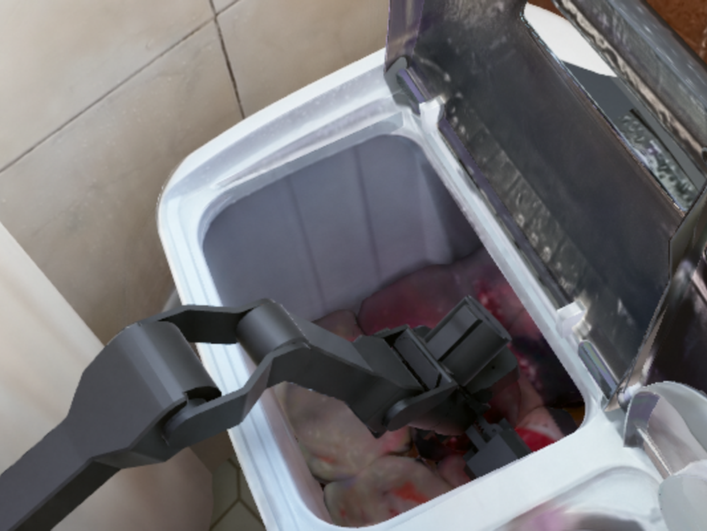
Relative to the camera, is point x=312, y=283 nearer than point x=350, y=112? (Y/N) -> N.
Point x=398, y=236 and point x=377, y=388: which one is nearer to the camera? -> point x=377, y=388
Which has more distance from the camera: point x=499, y=368 or point x=218, y=529? -> point x=218, y=529
